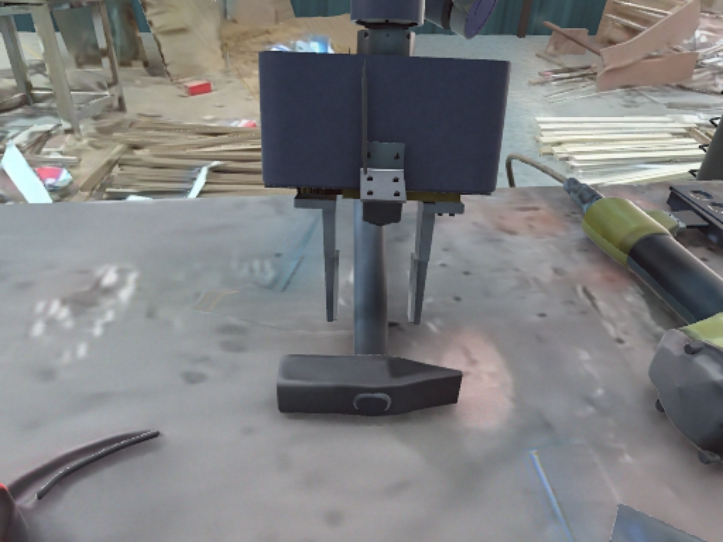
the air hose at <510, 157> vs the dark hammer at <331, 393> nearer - The dark hammer
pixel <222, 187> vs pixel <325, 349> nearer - Pixel <325, 349>
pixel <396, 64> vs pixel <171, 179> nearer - Pixel <396, 64>
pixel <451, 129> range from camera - 36.5cm
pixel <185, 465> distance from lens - 34.3cm
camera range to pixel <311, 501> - 32.7cm
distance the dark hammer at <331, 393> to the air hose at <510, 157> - 43.9cm
